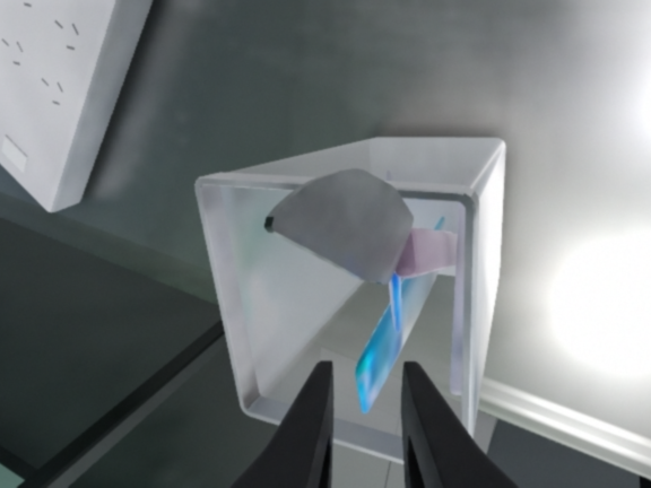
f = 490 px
The camera is separated from the paring knife at (359, 232) by 93 millimeters.
The range from the camera to the flat blue strip at (395, 305) is 139 millimeters.
Measured from the camera, the white power strip at (83, 67) is 276 millimeters away.
The image puts pixel (67, 63) at a depth of 281 millimeters.
Measured in 3D, the distance from the white power strip at (83, 67) to the paring knife at (359, 232) is 250 millimeters.
The distance between the camera and pixel (89, 200) comes out to 374 millimeters.
From the lens, pixel (392, 266) is about 131 millimeters away.
Seen from the camera, pixel (578, 384) lies at a depth of 244 millimeters.
